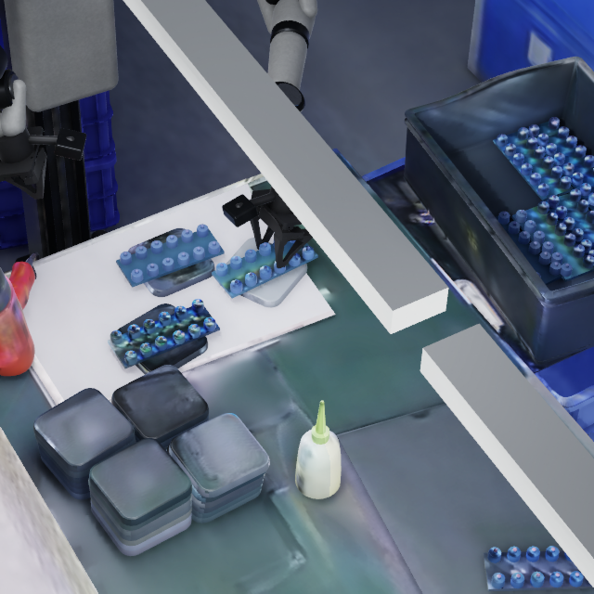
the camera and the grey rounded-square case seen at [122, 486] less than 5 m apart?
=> yes
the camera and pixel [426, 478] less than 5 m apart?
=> yes
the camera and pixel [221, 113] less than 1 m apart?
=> no
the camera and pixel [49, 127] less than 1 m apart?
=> no
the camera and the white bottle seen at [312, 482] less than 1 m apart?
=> no
